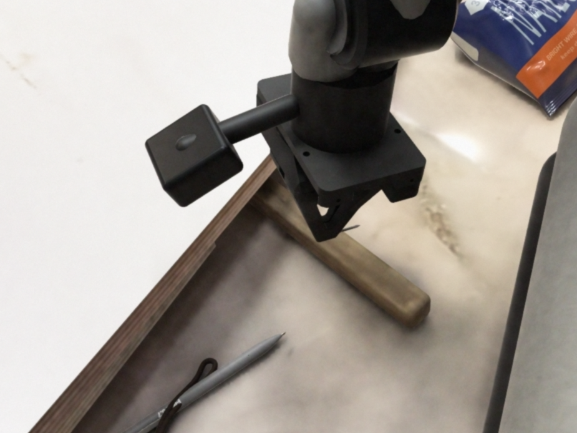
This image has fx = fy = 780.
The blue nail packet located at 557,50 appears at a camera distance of 678 mm.
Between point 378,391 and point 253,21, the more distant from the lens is point 253,21.
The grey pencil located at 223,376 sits 542 mm from the camera.
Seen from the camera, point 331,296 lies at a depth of 584 mm.
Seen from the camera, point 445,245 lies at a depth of 602 mm.
